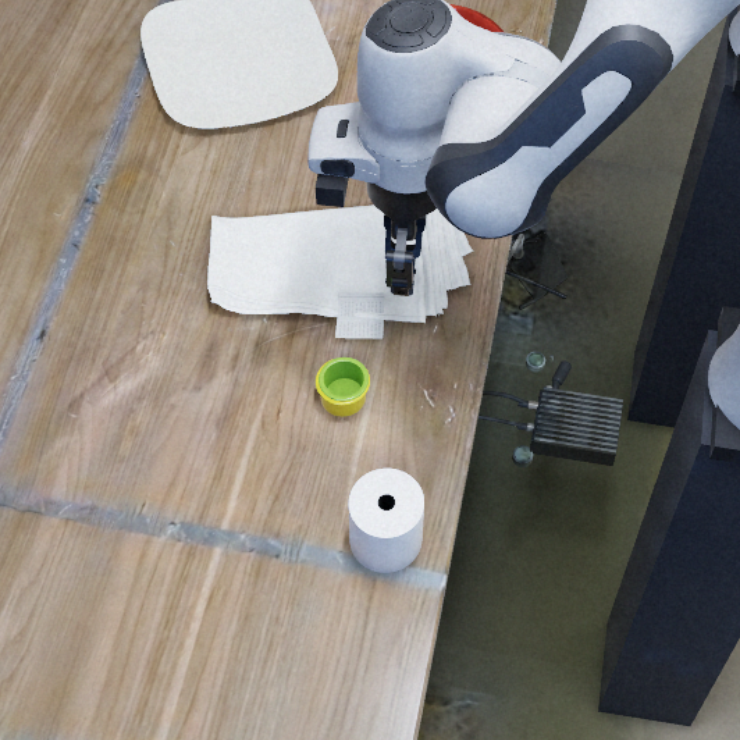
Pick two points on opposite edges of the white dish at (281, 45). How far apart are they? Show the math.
Actual span ≈ 21.2 cm
Edge pixels: (150, 75), (325, 38)
Span in the image = √((325 - 150)² + (75 - 38)²) = 179 px
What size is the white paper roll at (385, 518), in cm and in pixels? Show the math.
Actual span ≈ 10.4 cm
Edge pixels: (385, 468), (385, 573)
Span in the image = 573 - 468 = 105 px
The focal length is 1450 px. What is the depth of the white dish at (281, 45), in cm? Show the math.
Distance = focal length · actual span / span in the image = 1450 · 21.2 / 179 = 171.7 cm
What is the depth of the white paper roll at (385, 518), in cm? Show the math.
Distance = focal length · actual span / span in the image = 1450 · 10.4 / 105 = 143.6 cm
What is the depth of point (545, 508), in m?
2.378
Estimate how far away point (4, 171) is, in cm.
162.9
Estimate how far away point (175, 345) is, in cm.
151.2
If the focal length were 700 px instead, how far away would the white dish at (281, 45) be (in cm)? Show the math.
Distance = focal length · actual span / span in the image = 700 · 21.2 / 179 = 82.9 cm
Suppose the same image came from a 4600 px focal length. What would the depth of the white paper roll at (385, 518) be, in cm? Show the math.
Distance = focal length · actual span / span in the image = 4600 · 10.4 / 105 = 455.6 cm
